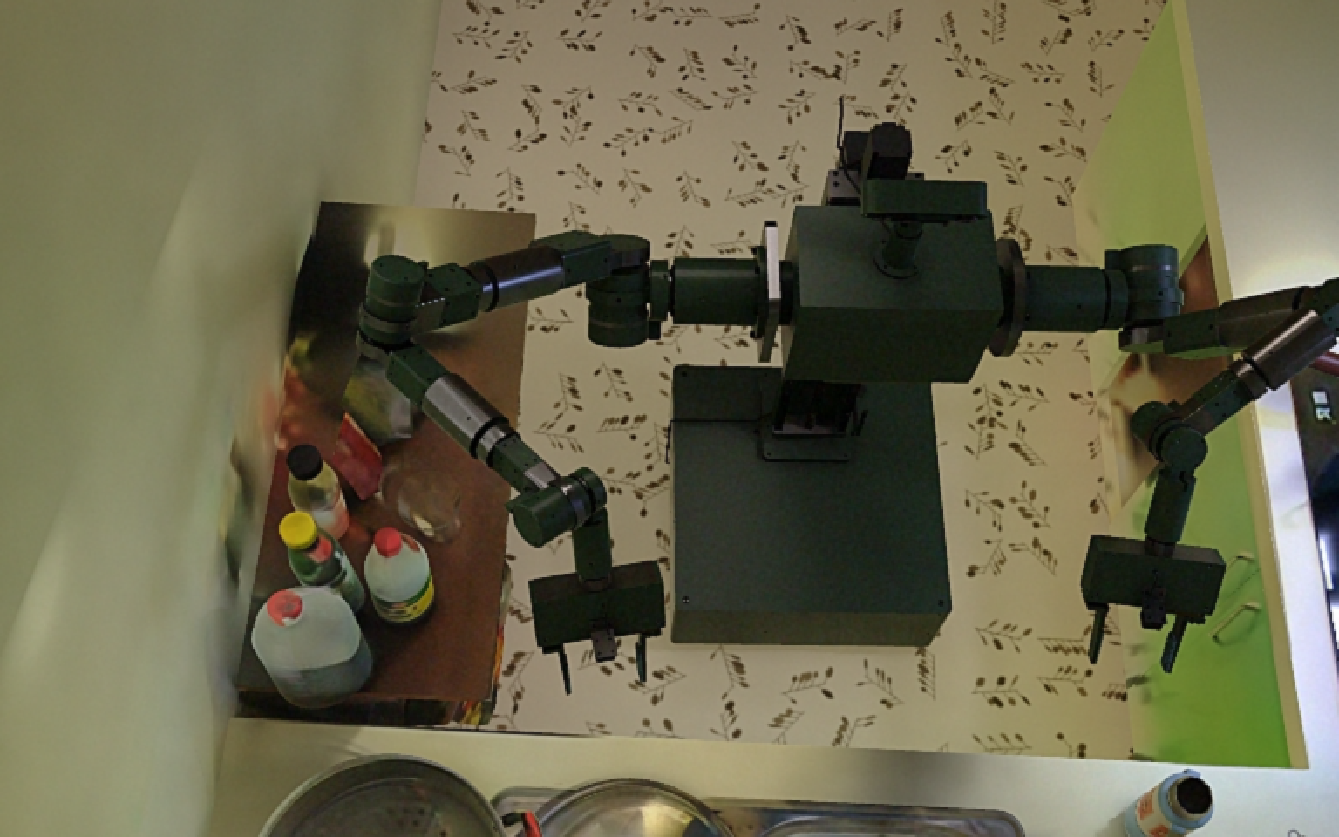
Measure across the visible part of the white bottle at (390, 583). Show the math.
Real span ≈ 8.2 cm
Edges: (369, 590), (430, 571)
Span in the image = √((430 − 369)² + (590 − 571)²) = 64 px
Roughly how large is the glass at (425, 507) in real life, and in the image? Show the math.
Real span ≈ 8.9 cm
Edges: (415, 528), (443, 472)
Span in the image = √((443 − 415)² + (528 − 472)²) = 63 px
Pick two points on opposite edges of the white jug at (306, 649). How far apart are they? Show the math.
Real span ≈ 13.4 cm
Edges: (268, 673), (356, 620)
Span in the image = √((356 − 268)² + (673 − 620)²) = 103 px
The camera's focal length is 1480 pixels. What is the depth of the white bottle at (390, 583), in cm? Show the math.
Distance = focal length × real span / span in the image = 1480 × 8.2 / 64 = 189.6 cm
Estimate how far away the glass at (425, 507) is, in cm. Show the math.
Distance = focal length × real span / span in the image = 1480 × 8.9 / 63 = 209.1 cm
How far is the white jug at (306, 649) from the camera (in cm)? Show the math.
Distance = focal length × real span / span in the image = 1480 × 13.4 / 103 = 192.5 cm
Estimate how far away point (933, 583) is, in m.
2.737
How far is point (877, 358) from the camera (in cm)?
205.9
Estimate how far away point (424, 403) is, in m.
1.706
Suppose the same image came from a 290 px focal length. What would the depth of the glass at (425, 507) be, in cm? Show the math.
Distance = focal length × real span / span in the image = 290 × 8.9 / 63 = 41.0 cm
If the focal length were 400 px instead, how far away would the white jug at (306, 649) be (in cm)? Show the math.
Distance = focal length × real span / span in the image = 400 × 13.4 / 103 = 52.0 cm
